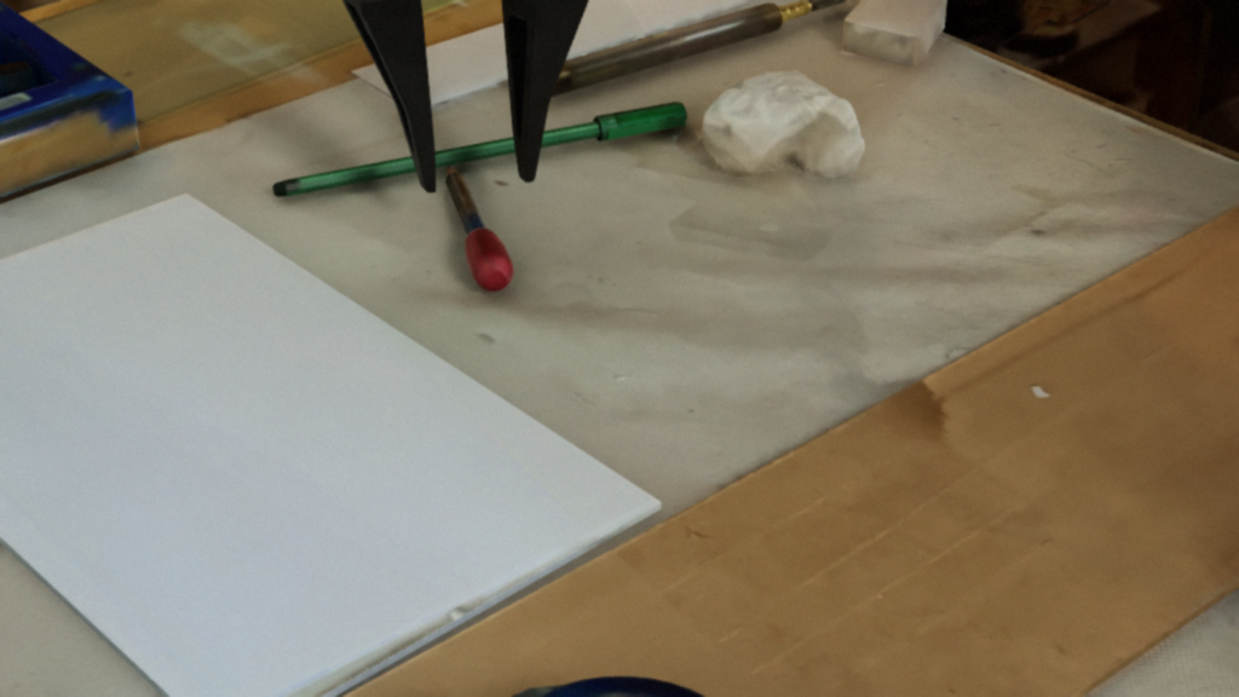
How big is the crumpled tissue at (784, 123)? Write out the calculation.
Real size: about 5.9 cm
Endpoints: (703, 121), (858, 125)
Size in pixels = sqrt((858 - 703)^2 + (125 - 121)^2) = 155 px
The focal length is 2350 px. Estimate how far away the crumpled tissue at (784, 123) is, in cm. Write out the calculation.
Depth = focal length * real size / size in pixels = 2350 * 5.9 / 155 = 89.5 cm
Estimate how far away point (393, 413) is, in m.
0.759
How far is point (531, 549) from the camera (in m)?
0.697
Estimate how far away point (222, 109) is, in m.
0.952
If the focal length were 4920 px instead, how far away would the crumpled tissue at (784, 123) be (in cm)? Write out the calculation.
Depth = focal length * real size / size in pixels = 4920 * 5.9 / 155 = 187.3 cm
